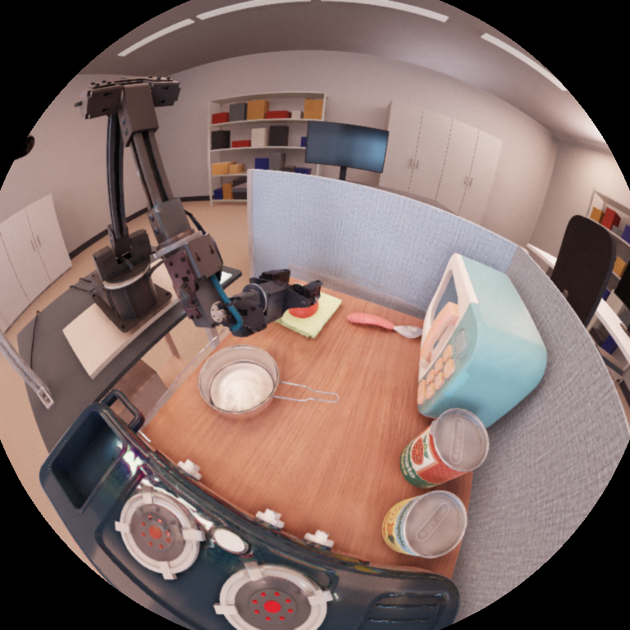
What is the direct line distance between the silver pot at pixel <245, 376> and the tomato sauce can at pixel <464, 449>?
(A) 77 millimetres
(B) 177 millimetres
(C) 267 millimetres
(D) 117 millimetres
Answer: C
Which one's nearer, the silver pot at pixel <245, 376> or the yellow-green cloth at pixel <323, 311>?
(A) the yellow-green cloth
(B) the silver pot
Answer: B
The microwave at pixel <488, 343> — depth?
(A) 27 millimetres
(B) 91 millimetres
(C) 50 millimetres
(D) 166 millimetres
Answer: D
Next: pixel <422, 424> or the spoon at pixel <361, 319>, which is closer to the camera?
(A) the spoon at pixel <361, 319>
(B) pixel <422, 424>
Answer: B
What is the distance between the yellow-green cloth at pixel <323, 311> and the microwave at pixel <488, 343>, measured point to point?
(A) 445 millimetres
(B) 272 millimetres
(C) 167 millimetres
(D) 727 millimetres
Answer: B
